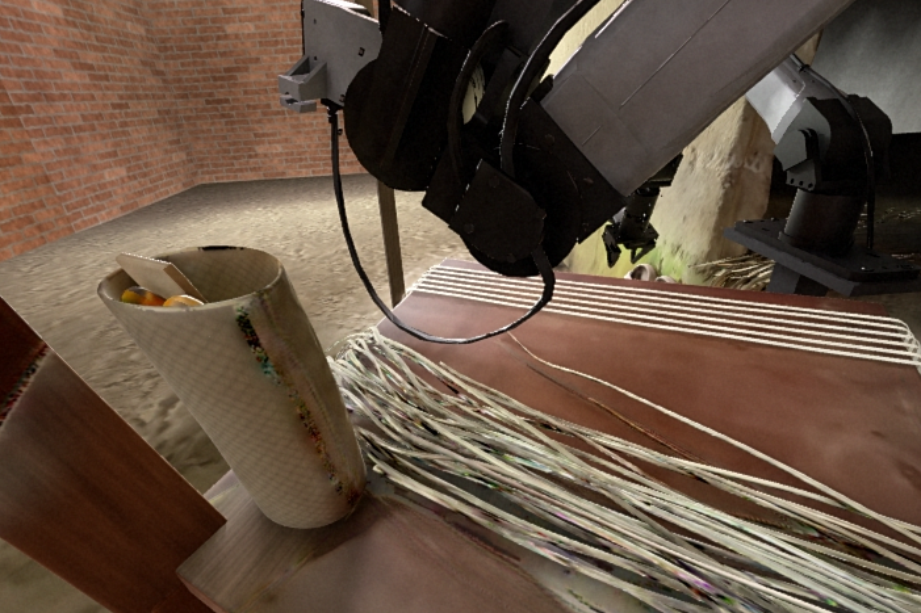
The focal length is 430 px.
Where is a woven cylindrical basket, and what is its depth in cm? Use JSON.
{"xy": [255, 370], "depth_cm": 15.8}
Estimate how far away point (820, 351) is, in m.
0.328
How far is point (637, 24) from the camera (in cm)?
14.5
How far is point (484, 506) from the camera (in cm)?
23.1
